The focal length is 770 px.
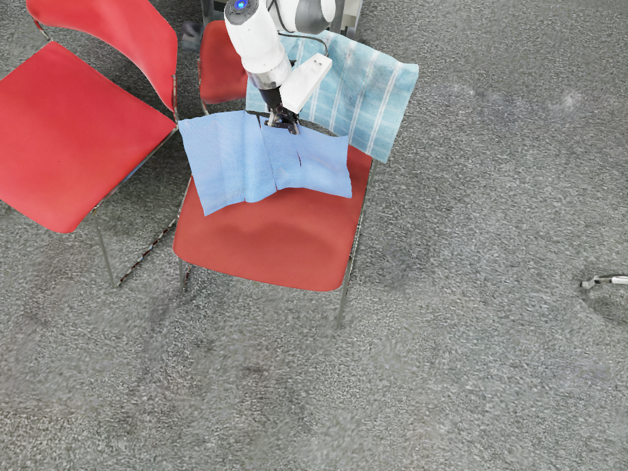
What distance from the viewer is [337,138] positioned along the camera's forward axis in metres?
1.65

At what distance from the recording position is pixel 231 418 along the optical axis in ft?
7.15

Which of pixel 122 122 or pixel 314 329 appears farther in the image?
pixel 314 329

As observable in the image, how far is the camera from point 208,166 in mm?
1800

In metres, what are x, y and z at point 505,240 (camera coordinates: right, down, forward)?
(0.614, 0.016, 2.451)

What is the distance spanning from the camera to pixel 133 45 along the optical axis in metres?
1.88

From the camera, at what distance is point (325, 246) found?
189.8 cm

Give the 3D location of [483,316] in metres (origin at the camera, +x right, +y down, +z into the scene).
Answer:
(0.519, 0.249, 2.346)

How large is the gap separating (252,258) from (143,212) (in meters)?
0.66

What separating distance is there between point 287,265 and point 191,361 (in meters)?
0.54

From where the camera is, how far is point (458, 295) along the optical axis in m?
2.37

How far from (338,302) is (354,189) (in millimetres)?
468

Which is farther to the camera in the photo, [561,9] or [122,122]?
[561,9]

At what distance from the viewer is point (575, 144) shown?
2609 mm

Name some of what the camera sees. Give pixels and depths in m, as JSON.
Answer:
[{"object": "bright red chair", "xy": [48, 148], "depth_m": 1.977}, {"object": "blue cloth", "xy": [238, 137], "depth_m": 1.760}]

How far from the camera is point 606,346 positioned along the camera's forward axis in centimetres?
233.4

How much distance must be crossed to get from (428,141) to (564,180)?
470 millimetres
